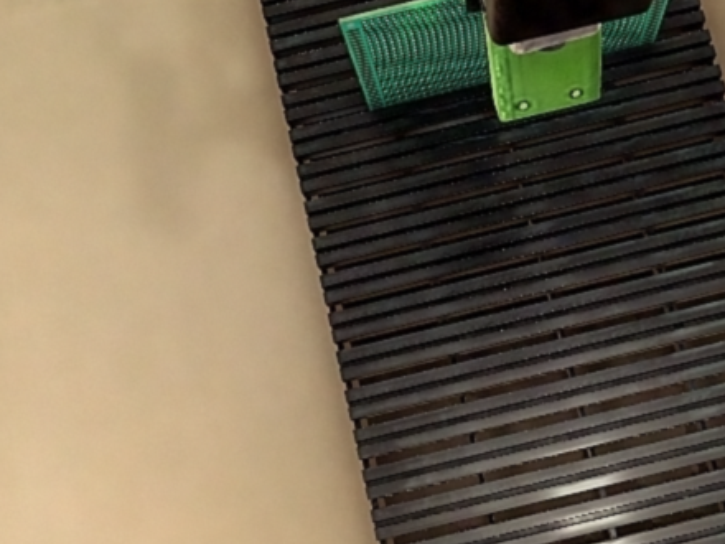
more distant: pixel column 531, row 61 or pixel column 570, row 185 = Pixel column 570, row 185.
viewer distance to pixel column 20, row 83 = 451 mm.
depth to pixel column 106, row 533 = 395 mm.
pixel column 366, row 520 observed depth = 379 mm.
